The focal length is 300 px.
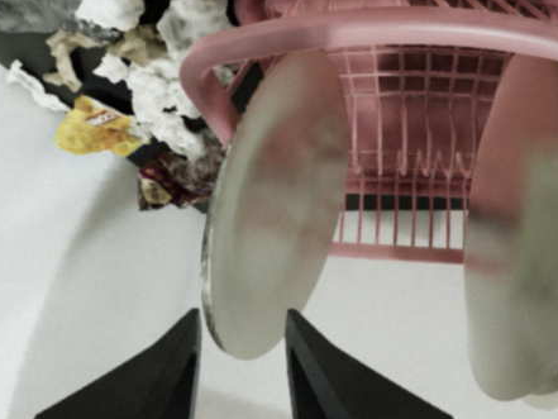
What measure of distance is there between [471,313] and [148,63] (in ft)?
1.089

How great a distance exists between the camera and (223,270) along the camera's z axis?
154 mm

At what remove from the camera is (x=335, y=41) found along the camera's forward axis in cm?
11.1

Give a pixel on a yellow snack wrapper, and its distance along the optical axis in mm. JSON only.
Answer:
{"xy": [123, 139], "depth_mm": 341}

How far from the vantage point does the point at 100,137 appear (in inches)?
13.62

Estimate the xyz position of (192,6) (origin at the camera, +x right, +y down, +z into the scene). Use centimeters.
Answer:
(-5.6, -14.4, 17.5)

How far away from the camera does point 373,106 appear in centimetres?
29.1

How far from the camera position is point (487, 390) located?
13.9 cm

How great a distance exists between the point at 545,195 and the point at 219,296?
16.8cm

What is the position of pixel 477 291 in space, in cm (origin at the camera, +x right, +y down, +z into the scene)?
(13.7, 5.3, 17.2)

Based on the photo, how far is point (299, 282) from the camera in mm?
293

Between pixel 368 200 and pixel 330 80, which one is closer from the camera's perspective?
pixel 330 80

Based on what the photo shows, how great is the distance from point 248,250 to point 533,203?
6.83 inches

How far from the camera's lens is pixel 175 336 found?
0.077 meters

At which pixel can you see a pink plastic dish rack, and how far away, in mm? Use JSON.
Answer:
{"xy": [391, 20], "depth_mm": 99}

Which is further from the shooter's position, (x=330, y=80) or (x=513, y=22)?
(x=330, y=80)

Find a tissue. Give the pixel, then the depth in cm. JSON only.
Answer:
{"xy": [168, 128], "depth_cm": 34.1}

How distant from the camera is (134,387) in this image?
4.9cm

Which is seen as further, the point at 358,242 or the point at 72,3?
the point at 358,242

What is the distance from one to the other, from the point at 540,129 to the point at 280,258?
217 mm
